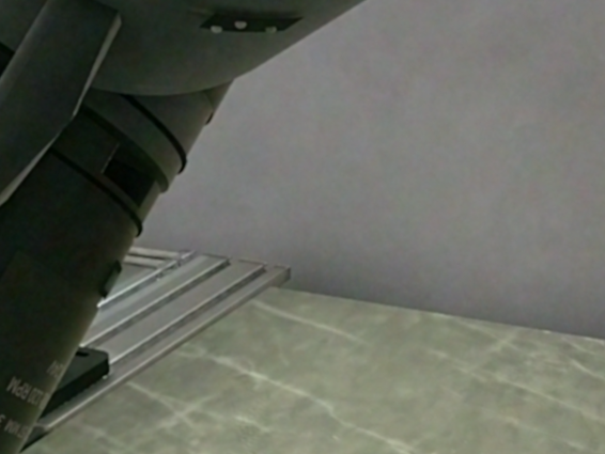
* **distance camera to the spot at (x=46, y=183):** 18.4 centimeters
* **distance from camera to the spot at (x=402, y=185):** 89.7 centimeters
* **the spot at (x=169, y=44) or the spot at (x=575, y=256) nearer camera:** the spot at (x=169, y=44)
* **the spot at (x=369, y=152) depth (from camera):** 90.2 centimeters
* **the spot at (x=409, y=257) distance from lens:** 90.9 centimeters
